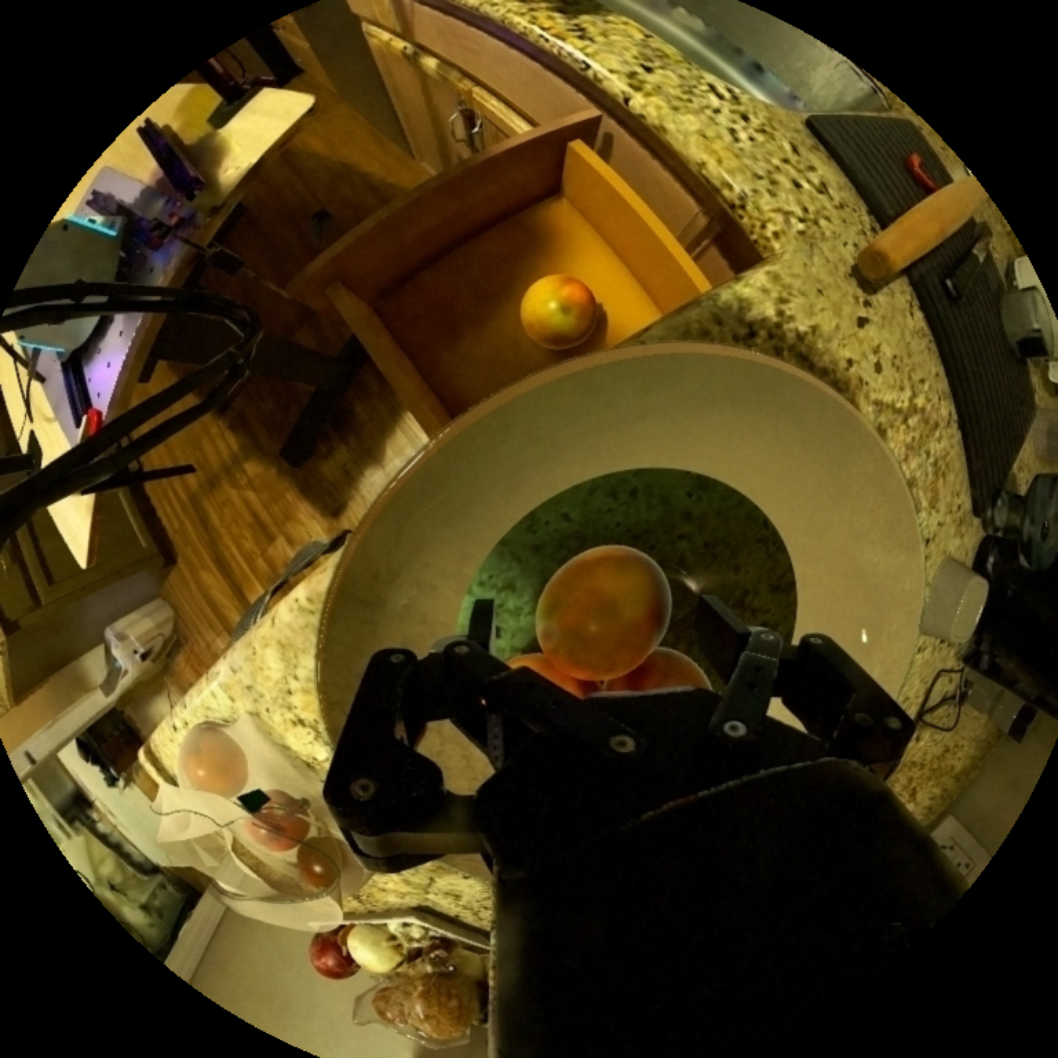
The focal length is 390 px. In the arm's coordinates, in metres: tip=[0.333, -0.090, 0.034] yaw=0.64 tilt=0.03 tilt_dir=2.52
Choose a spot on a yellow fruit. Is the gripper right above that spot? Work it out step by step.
Yellow fruit: at (571, 301)
Where the gripper would land: (582, 578)
Gap right in the picture ≈ 0.004 m
Gap up in the picture ≈ 0.189 m
Picture right, in the arm's axes = (cos(yaw), sin(yaw)) = (cos(0.64), sin(0.64)) = (0.802, 0.597)
Picture up, in the arm's axes = (-sin(yaw), cos(yaw)) = (-0.597, 0.802)
Move = gap right × picture right + gap up × picture up = 0.004 × (0.802, 0.597) + 0.189 × (-0.597, 0.802) = (-0.110, 0.154) m
Target = tip + move = (0.333, -0.090) + (-0.110, 0.154) = (0.223, 0.064) m
Distance to move = √((-0.110)² + 0.154²) = 0.189 m
Lined up (within 0.02 m)? 0.189 ≥ 0.02, so no
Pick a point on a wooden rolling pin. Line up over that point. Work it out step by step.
Wooden rolling pin: at (875, 269)
Where the gripper would land: (582, 578)
Gap right in the picture ≈ 0.202 m
Gap up in the picture ≈ 0.213 m
Picture right, in the arm's axes = (cos(yaw), sin(yaw)) = (cos(0.64), sin(0.64)) = (0.802, 0.597)
Picture up, in the arm's axes = (-sin(yaw), cos(yaw)) = (-0.597, 0.802)
Move = gap right × picture right + gap up × picture up = 0.202 × (0.802, 0.597) + 0.213 × (-0.597, 0.802) = (0.035, 0.291) m
Target = tip + move = (0.333, -0.090) + (0.035, 0.291) = (0.368, 0.201) m
Distance to move = √(0.035² + 0.291²) = 0.293 m
Already lined up (within 0.02 m)? 0.293 ≥ 0.02, so no
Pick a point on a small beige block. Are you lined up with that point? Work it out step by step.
Small beige block: at (960, 617)
Where the gripper would land: (582, 578)
Gap right in the picture ≈ 0.377 m
Gap up in the picture ≈ -0.048 m
Picture right, in the arm's axes = (cos(yaw), sin(yaw)) = (cos(0.64), sin(0.64)) = (0.802, 0.597)
Picture up, in the arm's axes = (-sin(yaw), cos(yaw)) = (-0.597, 0.802)
Move = gap right × picture right + gap up × picture up = 0.377 × (0.802, 0.597) + (-0.048) × (-0.597, 0.802) = (0.331, 0.187) m
Target = tip + move = (0.333, -0.090) + (0.331, 0.187) = (0.664, 0.097) m
Distance to move = √(0.331² + 0.187²) = 0.380 m
Lined up (within 0.02 m)? 0.380 ≥ 0.02, so no
